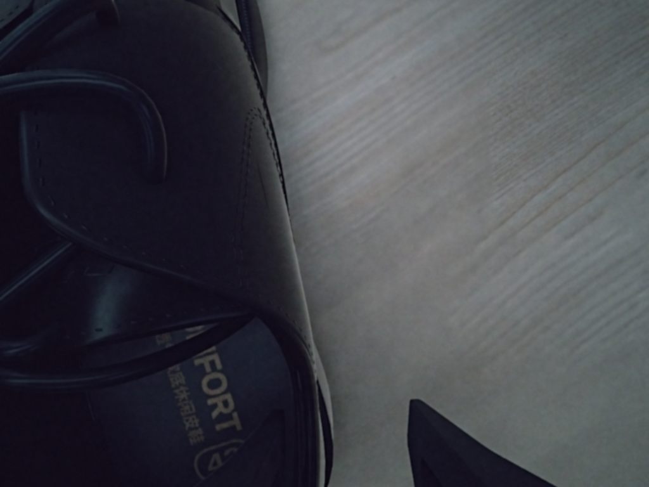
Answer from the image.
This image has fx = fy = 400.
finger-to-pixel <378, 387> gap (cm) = 7.2
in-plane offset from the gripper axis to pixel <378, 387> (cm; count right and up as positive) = (1.8, -3.3)
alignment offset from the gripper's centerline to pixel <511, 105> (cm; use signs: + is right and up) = (7.1, 8.7)
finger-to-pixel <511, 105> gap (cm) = 14.0
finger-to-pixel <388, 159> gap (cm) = 10.4
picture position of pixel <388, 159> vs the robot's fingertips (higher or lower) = higher
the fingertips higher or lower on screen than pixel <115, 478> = higher
